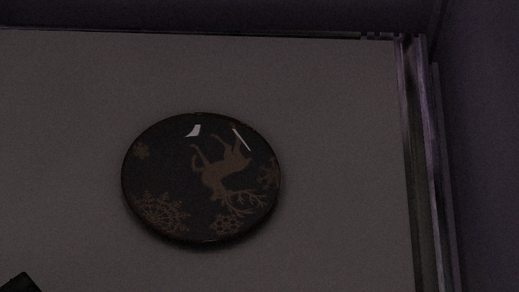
For a two-finger grasp, how wide is the grey plate?
Answer: 0.7 ft.
How much distance separates the camera from the grey plate?
Answer: 4.9 ft.
